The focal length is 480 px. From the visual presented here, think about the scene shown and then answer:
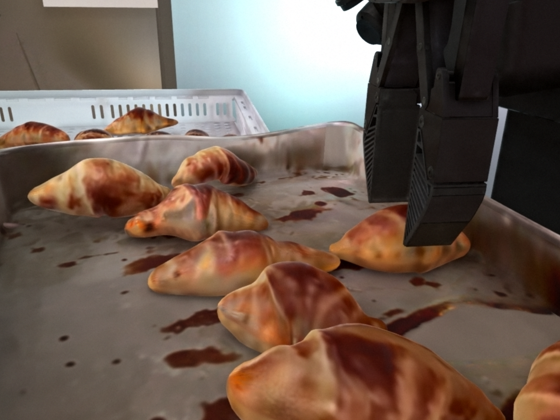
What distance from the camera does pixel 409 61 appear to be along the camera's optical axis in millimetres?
273

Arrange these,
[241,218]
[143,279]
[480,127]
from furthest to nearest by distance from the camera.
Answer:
[241,218]
[143,279]
[480,127]

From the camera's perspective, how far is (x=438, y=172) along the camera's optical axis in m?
0.216

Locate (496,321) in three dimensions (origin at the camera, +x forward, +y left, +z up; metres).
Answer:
(0.238, -0.106, -0.055)

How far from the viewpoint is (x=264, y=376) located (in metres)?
0.158

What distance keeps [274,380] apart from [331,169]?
0.316 meters

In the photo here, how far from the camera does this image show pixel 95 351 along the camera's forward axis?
0.705 ft

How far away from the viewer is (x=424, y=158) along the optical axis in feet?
0.743

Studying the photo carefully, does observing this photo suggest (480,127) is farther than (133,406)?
Yes

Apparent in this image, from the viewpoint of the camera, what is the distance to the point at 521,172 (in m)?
0.648

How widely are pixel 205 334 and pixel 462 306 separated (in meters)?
0.131

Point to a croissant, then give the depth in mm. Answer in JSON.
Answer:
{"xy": [92, 176], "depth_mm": 312}

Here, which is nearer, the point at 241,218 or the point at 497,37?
the point at 497,37

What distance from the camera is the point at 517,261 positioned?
270 millimetres

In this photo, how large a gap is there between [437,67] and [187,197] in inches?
6.50

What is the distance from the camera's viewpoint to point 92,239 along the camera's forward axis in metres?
0.316

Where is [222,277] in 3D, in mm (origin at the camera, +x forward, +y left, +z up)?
(250, 30, -35)

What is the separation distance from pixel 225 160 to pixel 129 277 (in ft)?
0.420
